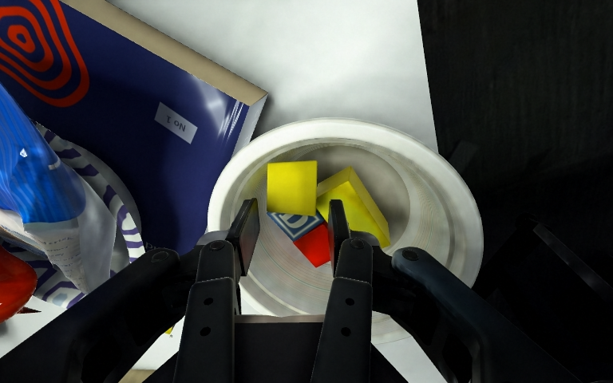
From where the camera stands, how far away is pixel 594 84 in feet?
2.48

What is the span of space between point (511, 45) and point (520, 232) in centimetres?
58.2

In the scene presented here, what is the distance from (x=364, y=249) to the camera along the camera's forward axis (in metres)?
0.10

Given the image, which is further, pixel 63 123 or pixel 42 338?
pixel 63 123

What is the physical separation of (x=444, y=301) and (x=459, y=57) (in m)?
0.93

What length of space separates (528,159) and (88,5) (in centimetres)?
112.1

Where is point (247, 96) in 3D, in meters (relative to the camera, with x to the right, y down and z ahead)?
(-0.034, -0.056, 0.154)

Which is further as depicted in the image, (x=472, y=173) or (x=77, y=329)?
(x=472, y=173)

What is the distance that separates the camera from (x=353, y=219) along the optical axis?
6.88 inches

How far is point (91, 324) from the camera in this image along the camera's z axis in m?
0.07

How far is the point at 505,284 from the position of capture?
85.8cm

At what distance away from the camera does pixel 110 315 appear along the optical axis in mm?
75

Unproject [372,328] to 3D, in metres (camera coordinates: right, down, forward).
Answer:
(0.045, 0.093, 0.180)

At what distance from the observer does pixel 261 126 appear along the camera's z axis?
19.4 centimetres

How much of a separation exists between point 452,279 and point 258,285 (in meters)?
0.14

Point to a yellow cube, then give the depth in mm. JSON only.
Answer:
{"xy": [284, 192], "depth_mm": 146}

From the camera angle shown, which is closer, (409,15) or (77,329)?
(77,329)

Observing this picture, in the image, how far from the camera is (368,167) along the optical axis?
189 mm
